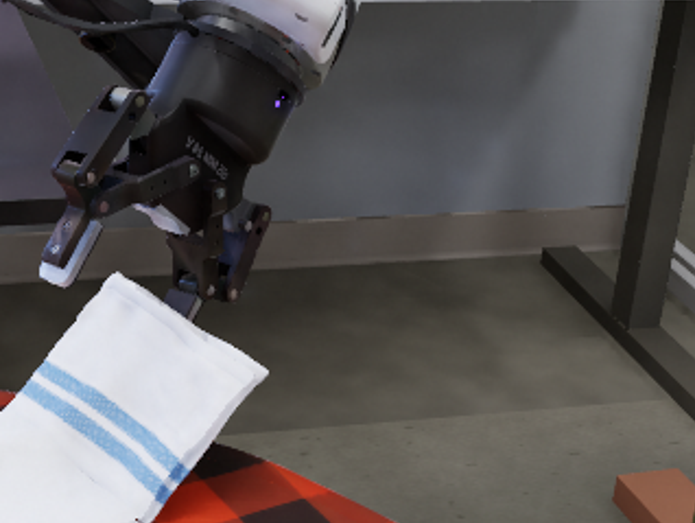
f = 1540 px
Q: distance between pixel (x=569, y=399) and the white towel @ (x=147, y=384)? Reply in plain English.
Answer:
roughly 5.8 ft
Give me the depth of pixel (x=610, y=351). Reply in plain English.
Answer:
Maybe 8.8 ft.
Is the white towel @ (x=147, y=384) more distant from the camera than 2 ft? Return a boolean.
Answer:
true
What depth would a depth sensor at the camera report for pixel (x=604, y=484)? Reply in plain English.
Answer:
Close to 7.5 ft.
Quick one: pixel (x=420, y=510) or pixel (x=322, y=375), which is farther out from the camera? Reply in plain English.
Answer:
Pixel (x=322, y=375) is the farther one.
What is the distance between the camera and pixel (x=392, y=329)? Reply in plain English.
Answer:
Estimated at 8.9 ft.
